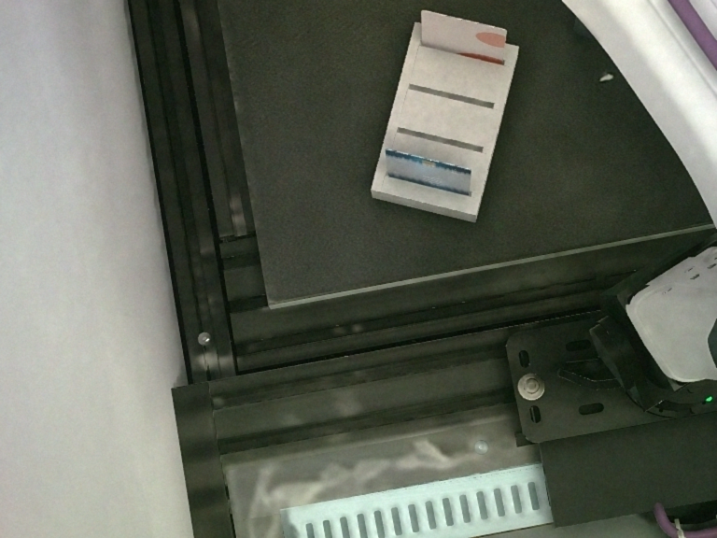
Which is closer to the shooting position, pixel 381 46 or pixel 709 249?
pixel 709 249

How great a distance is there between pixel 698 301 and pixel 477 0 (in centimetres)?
38.6

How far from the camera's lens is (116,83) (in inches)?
43.09

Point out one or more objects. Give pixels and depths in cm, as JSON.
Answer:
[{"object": "card stand", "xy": [456, 102], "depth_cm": 109.6}, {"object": "red patterned card", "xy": [470, 32], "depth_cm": 105.4}]

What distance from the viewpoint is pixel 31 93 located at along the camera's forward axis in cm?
79.6

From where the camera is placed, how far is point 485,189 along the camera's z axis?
1.111 meters

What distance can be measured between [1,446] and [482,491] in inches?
20.05

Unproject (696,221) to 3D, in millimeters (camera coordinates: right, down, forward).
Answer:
(221, -31, 1101)

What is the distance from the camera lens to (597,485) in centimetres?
105.8

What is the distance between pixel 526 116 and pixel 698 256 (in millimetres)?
241

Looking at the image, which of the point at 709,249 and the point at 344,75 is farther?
the point at 344,75

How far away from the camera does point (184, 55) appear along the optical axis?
4.020 ft

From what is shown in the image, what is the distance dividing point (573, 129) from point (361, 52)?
0.493 ft

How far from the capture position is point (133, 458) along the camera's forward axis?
0.902m

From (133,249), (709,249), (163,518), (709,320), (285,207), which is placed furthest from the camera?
(285,207)

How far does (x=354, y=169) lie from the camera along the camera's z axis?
43.97 inches

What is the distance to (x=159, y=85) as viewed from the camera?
118.1 centimetres

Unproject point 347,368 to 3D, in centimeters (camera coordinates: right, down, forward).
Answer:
(-0.7, 6.4, 109.3)
